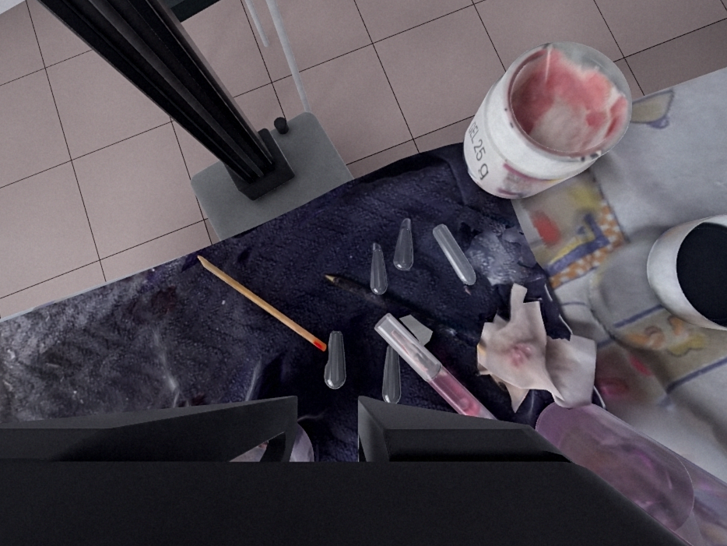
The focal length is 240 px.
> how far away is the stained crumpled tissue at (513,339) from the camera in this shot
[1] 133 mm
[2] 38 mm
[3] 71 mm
[1]
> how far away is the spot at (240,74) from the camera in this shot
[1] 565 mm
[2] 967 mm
[2]
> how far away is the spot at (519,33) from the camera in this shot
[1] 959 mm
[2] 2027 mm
[1]
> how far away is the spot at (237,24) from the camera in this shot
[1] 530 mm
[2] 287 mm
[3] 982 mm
[3]
